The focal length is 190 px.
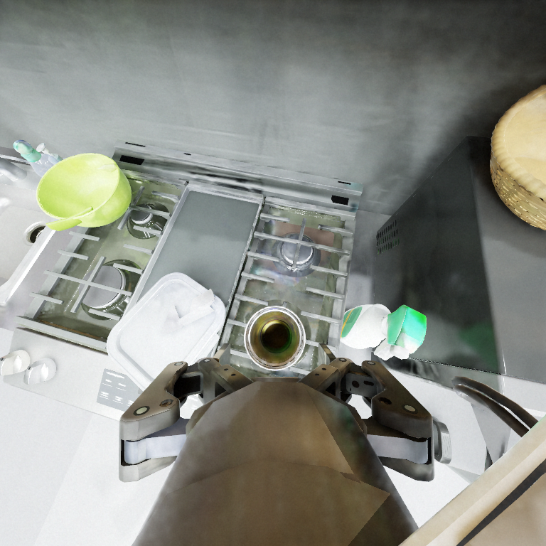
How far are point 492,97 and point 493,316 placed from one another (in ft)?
1.197

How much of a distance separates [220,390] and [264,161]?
0.566m

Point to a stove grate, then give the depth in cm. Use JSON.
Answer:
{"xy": [338, 301], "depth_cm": 45.0}

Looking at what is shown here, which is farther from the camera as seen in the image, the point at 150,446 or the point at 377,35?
the point at 377,35

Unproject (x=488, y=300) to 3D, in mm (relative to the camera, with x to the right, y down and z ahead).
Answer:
(248, 32, 218)

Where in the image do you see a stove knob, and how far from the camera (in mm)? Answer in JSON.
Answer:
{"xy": [47, 365], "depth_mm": 427}

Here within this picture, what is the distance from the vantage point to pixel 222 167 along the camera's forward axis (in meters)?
0.541

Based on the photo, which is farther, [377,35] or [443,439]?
[443,439]

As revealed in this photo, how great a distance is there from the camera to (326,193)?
1.695 feet

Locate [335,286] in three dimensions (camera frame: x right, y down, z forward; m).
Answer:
(0.154, 0.032, 0.464)

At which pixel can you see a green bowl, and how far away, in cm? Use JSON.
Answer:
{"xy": [79, 187], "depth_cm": 52.5}

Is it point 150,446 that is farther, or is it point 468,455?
point 468,455

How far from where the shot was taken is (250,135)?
470mm

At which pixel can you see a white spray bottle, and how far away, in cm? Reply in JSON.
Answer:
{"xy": [353, 331], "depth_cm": 38.0}

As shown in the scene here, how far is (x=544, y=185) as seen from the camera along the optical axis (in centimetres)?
18.6

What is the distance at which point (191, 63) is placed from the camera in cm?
36.3

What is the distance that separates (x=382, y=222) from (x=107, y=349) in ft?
2.516

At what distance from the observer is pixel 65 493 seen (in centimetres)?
109.1

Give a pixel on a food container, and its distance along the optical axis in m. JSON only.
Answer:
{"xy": [173, 325], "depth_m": 0.369}

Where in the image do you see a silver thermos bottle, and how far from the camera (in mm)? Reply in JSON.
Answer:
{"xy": [276, 347], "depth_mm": 393}

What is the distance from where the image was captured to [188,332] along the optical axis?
1.210 feet

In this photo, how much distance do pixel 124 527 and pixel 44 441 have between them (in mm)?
709

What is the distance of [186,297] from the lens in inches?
15.70
